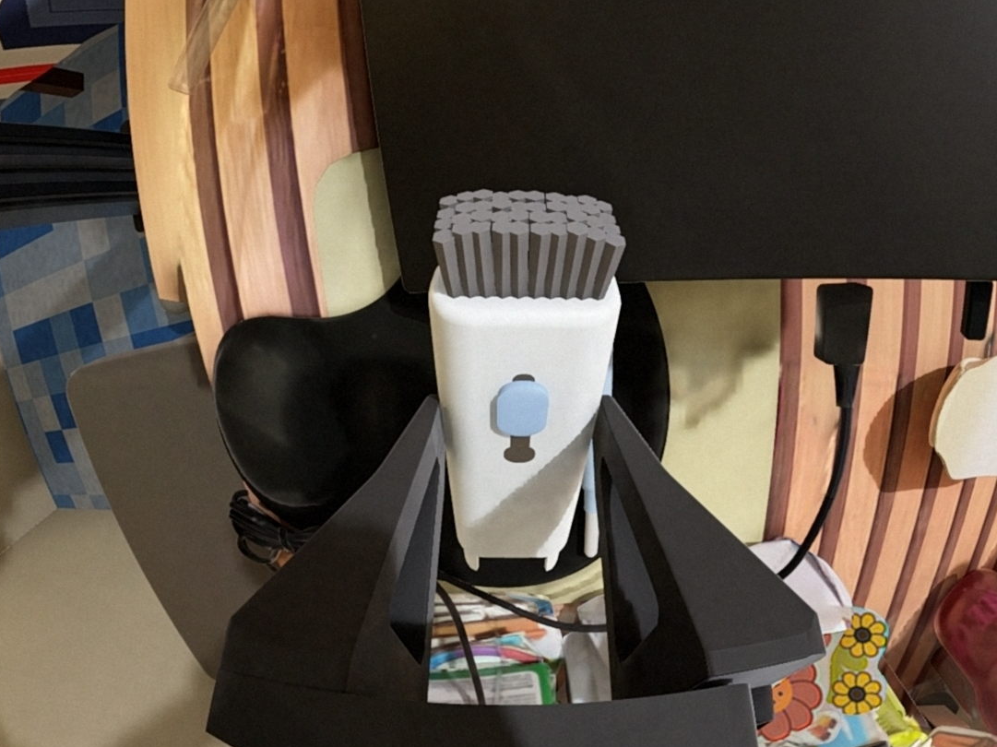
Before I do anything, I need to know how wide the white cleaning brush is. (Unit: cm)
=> 3.6 centimeters.
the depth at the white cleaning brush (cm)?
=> 10.7 centimeters.
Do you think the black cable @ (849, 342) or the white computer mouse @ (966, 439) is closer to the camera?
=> The black cable.
